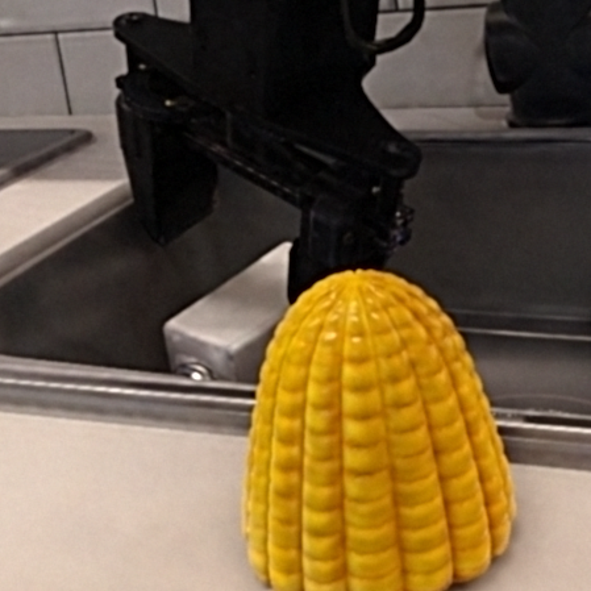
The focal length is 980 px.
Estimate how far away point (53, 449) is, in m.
0.175
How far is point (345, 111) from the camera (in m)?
0.249
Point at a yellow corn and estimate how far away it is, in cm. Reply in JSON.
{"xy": [385, 433], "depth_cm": 12.3}
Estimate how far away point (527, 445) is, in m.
0.155
